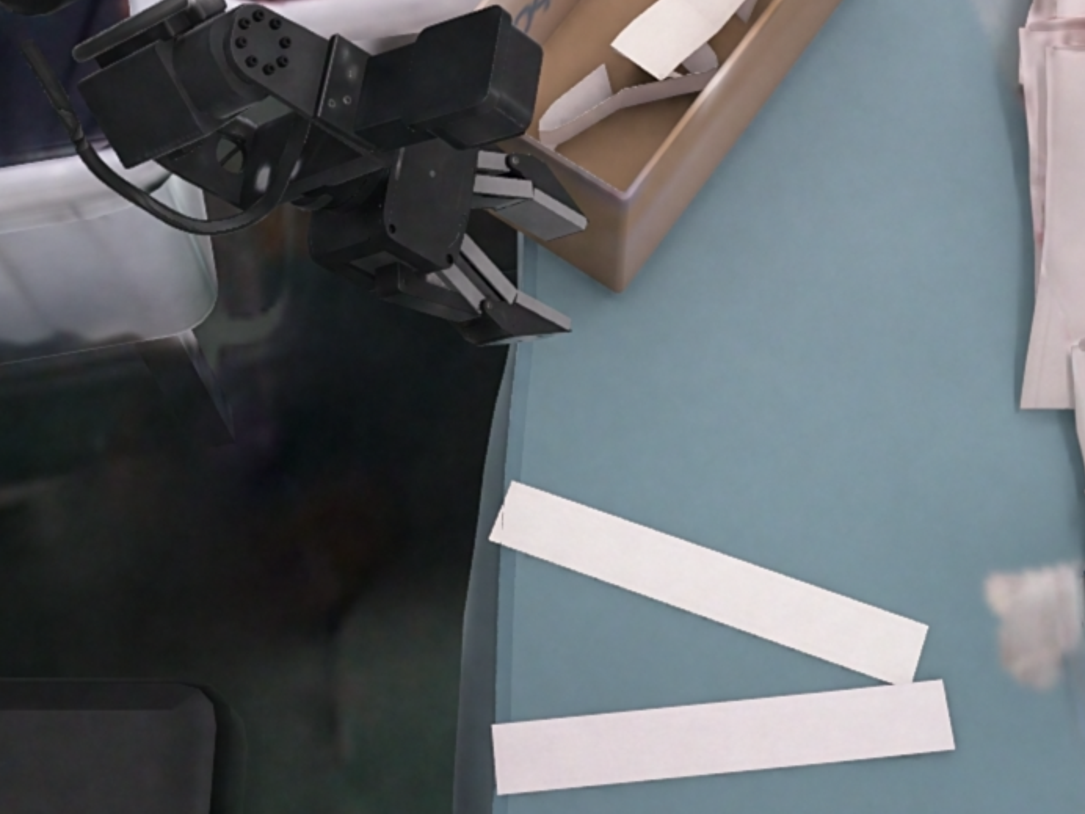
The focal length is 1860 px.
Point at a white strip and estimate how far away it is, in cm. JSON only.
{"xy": [577, 759], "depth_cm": 94.4}
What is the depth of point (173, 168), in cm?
81.1
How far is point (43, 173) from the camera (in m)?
1.165
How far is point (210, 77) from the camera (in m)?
0.737
